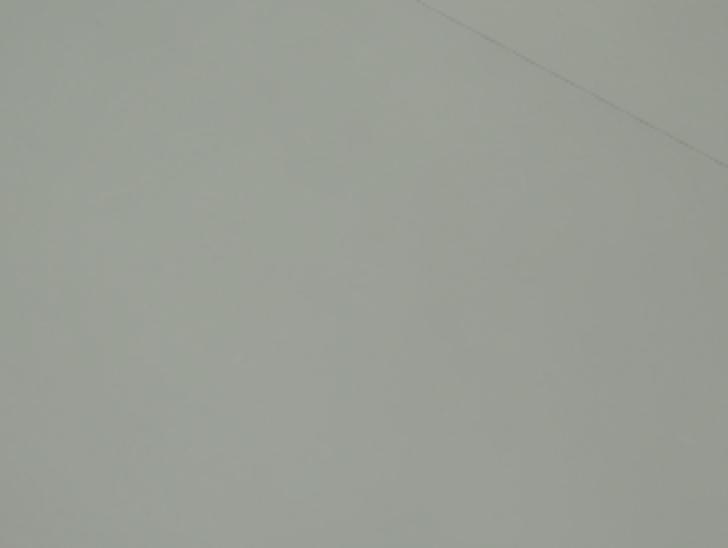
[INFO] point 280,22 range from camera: 39.0 centimeters
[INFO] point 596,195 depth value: 37.8 centimeters
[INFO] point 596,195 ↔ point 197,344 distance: 10.6 centimeters
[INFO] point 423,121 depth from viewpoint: 38.1 centimeters
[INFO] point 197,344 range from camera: 33.1 centimeters
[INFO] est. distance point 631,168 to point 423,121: 5.0 centimeters
